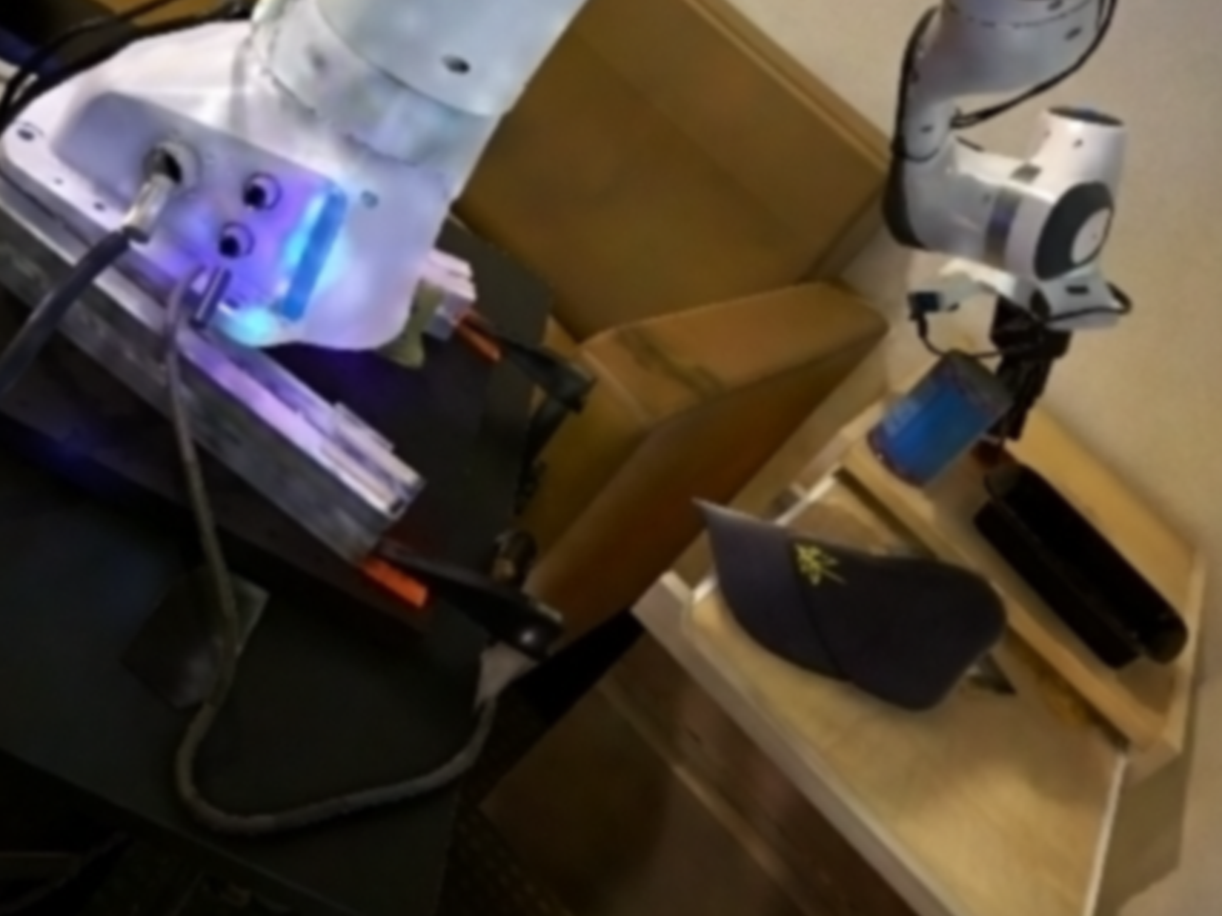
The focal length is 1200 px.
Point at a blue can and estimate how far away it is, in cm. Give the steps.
Location: (942, 407)
Edge pixels: (887, 470), (988, 369)
Apparent size = √((988 − 887)² + (470 − 369)²) = 143 px
Real size ≈ 13.2 cm
Distance from the camera = focal length × real size ÷ apparent size = 1200 × 13.2 ÷ 143 = 110.8 cm
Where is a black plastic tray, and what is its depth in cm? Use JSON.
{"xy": [1051, 542], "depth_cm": 120.0}
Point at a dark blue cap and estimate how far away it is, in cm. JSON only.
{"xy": [902, 656], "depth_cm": 89.2}
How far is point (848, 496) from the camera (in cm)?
112.6
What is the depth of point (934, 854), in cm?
79.6
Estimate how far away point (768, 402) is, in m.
1.337
